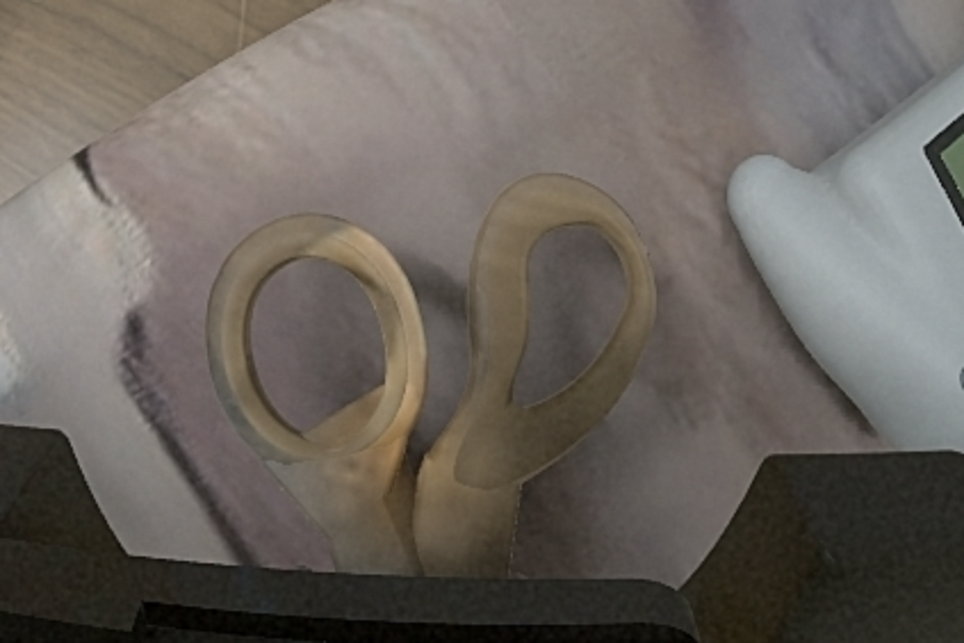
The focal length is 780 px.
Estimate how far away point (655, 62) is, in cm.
20.1
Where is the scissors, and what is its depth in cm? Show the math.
Position in the image: (358, 457)
Edge pixels: (230, 425), (644, 355)
Size in pixels = sqrt((644 - 230)^2 + (425 - 355)^2) = 420 px
Real size: about 8.2 cm
Depth = focal length * real size / size in pixels = 780 * 8.2 / 420 = 15.2 cm
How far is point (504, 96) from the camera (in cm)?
20.0
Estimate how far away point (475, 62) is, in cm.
20.0
